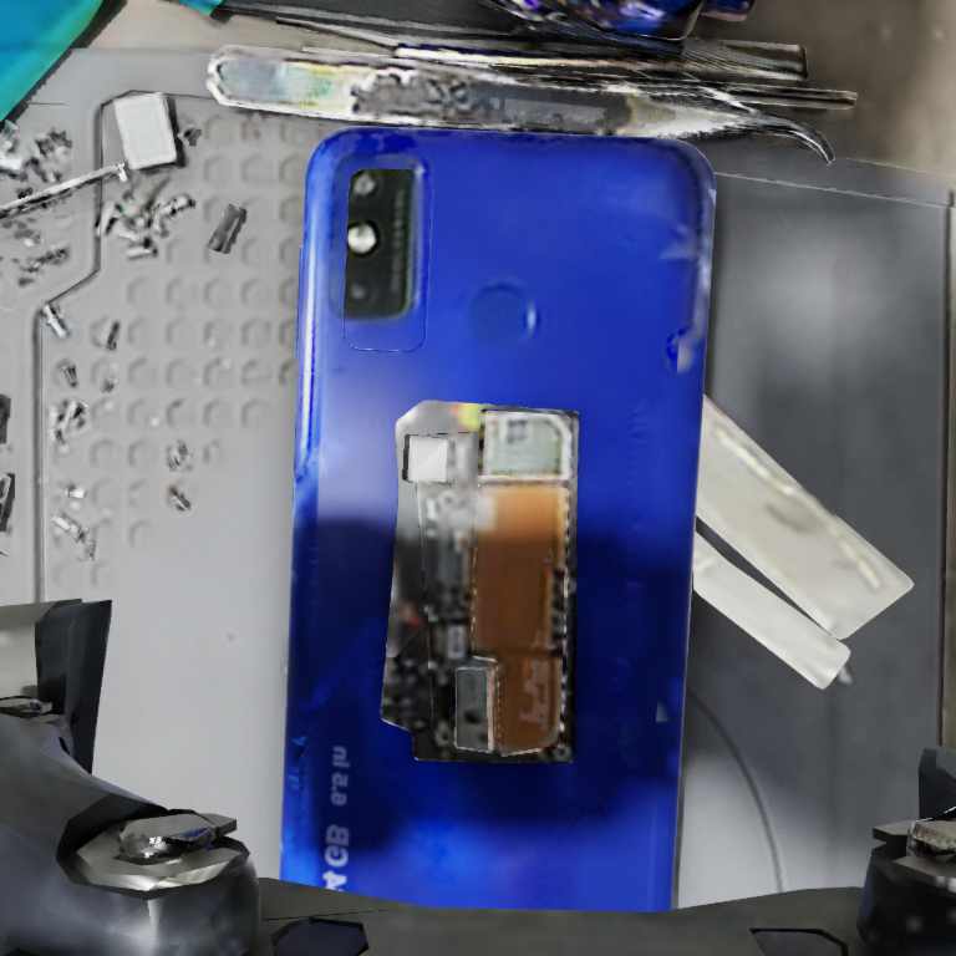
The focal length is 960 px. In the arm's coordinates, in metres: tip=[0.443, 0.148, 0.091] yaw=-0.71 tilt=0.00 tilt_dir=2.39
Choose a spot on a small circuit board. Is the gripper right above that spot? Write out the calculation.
Small circuit board: pixel (442, 687)
Going straight down, the gripper lands at: (500, 702)
Gap right in the picture ~ -0.011 m
Gap up in the picture ~ 0.002 m
Picture right, in the arm's axes = (cos(yaw), sin(yaw)) = (cos(-0.71), sin(-0.71)) = (0.758, -0.652)
Picture up, in the arm's axes = (-sin(yaw), cos(yaw)) = (0.652, 0.758)
Move = gap right * picture right + gap up * picture up = -0.011 * (0.758, -0.652) + 0.002 * (0.652, 0.758) = (-0.007, 0.009) m
New position = tip + move = (0.443, 0.148) + (-0.007, 0.009) = (0.436, 0.157) m
Length of the move = sqrt((-0.007)**2 + 0.009**2) = 0.011 m
Lined up (within 0.02 m)? 0.011 < 0.02, so yes
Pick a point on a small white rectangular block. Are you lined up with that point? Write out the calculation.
Small white rectangular block: pixel (147, 151)
Going straight down, the gripper lands at: (500, 702)
Gap right in the picture ~ -0.069 m
Gap up in the picture ~ 0.104 m
Picture right, in the arm's axes = (cos(yaw), sin(yaw)) = (cos(-0.71), sin(-0.71)) = (0.758, -0.652)
Picture up, in the arm's axes = (-sin(yaw), cos(yaw)) = (0.652, 0.758)
Move = gap right * picture right + gap up * picture up = -0.069 * (0.758, -0.652) + 0.104 * (0.652, 0.758) = (0.016, 0.124) m
New position = tip + move = (0.443, 0.148) + (0.016, 0.124) = (0.459, 0.272) m
Length of the move = sqrt(0.016**2 + 0.124**2) = 0.125 m
Lined up (within 0.02 m)? 0.125 >= 0.02, so no
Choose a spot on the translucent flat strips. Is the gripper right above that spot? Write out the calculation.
Translucent flat strips: pixel (733, 482)
Going straight down, the gripper lands at: (500, 702)
Gap right in the picture ~ 0.046 m
Gap up in the picture ~ 0.041 m
Picture right, in the arm's axes = (cos(yaw), sin(yaw)) = (cos(-0.71), sin(-0.71)) = (0.758, -0.652)
Picture up, in the arm's axes = (-sin(yaw), cos(yaw)) = (0.652, 0.758)
Move = gap right * picture right + gap up * picture up = 0.046 * (0.758, -0.652) + 0.041 * (0.652, 0.758) = (0.062, 0.001) m
New position = tip + move = (0.443, 0.148) + (0.062, 0.001) = (0.505, 0.149) m
Length of the move = sqrt(0.062**2 + 0.001**2) = 0.062 m
Lined up (within 0.02 m)? 0.062 >= 0.02, so no
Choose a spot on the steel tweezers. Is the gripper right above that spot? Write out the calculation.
Steel tweezers: pixel (535, 111)
Going straight down, the gripper lands at: (500, 702)
Gap right in the picture ~ 0.007 m
Gap up in the picture ~ 0.112 m
Picture right, in the arm's axes = (cos(yaw), sin(yaw)) = (cos(-0.71), sin(-0.71)) = (0.758, -0.652)
Picture up, in the arm's axes = (-sin(yaw), cos(yaw)) = (0.652, 0.758)
Move = gap right * picture right + gap up * picture up = 0.007 * (0.758, -0.652) + 0.112 * (0.652, 0.758) = (0.078, 0.080) m
New position = tip + move = (0.443, 0.148) + (0.078, 0.080) = (0.521, 0.228) m
Length of the move = sqrt(0.078**2 + 0.080**2) = 0.112 m
Lined up (within 0.02 m)? 0.112 >= 0.02, so no
